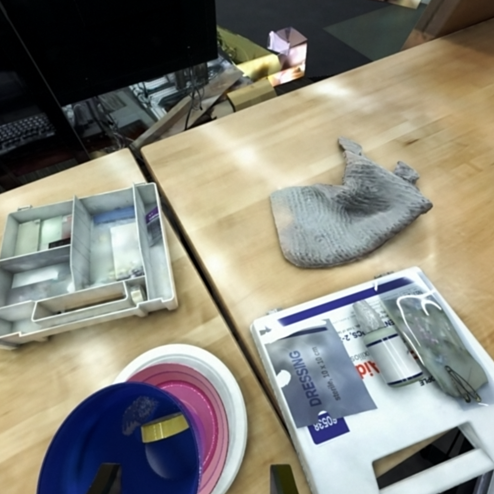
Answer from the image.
I'm about to grab the dressing packet at (x=310, y=355). How wide is it?
A) 1.5 in
B) 3.3 in
B) 3.3 in

Between the gray knitted cloth and the clear plastic packet at (x=450, y=348), what's closest to the camera?
A) the clear plastic packet
B) the gray knitted cloth
A) the clear plastic packet

Is the dressing packet at (x=310, y=355) farther from the camera than the yellow tape roll at (x=155, y=433), or is it the other way around?
A) the dressing packet
B) the yellow tape roll
A) the dressing packet

Compute the norm of the vector from the clear plastic packet at (x=450, y=348) to the yellow tape roll at (x=155, y=433).
A) 3.3 in
B) 12.2 in
C) 1.7 in
D) 6.4 in
B) 12.2 in

